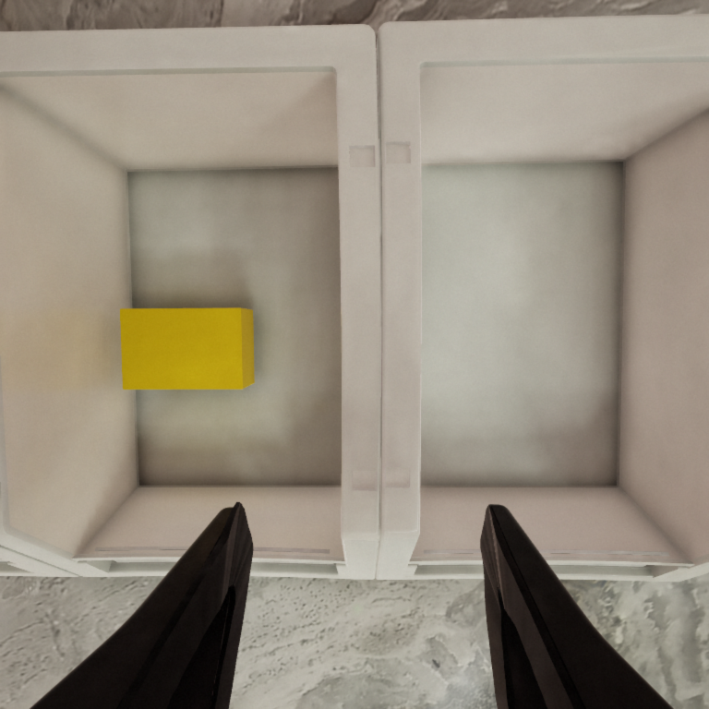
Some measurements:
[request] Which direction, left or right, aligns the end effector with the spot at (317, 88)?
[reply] left
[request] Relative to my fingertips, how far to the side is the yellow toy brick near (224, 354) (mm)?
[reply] left by 56
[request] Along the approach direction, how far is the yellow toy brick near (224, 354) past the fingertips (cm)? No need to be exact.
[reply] 9
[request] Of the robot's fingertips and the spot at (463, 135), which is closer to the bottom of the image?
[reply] the robot's fingertips
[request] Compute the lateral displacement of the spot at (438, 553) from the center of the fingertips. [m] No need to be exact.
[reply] right by 0.03
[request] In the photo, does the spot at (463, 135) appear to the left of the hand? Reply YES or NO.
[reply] NO
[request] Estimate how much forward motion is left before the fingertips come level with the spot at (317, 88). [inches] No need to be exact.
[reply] 4
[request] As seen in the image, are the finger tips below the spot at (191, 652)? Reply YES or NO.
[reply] NO
